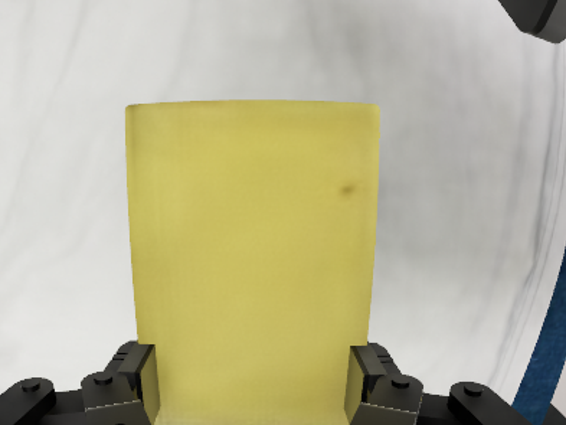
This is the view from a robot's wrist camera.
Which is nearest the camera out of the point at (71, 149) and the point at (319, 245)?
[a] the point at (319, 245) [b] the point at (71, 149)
[a]

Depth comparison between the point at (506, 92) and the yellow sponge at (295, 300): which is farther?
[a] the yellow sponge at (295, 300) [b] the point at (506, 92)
[b]

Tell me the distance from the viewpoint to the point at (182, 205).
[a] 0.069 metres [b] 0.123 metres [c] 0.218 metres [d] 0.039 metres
[b]

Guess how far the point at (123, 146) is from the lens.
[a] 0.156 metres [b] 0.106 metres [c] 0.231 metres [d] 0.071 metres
[c]

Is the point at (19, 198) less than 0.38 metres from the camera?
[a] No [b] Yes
[b]

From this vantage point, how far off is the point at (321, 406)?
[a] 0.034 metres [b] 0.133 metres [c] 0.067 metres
[b]

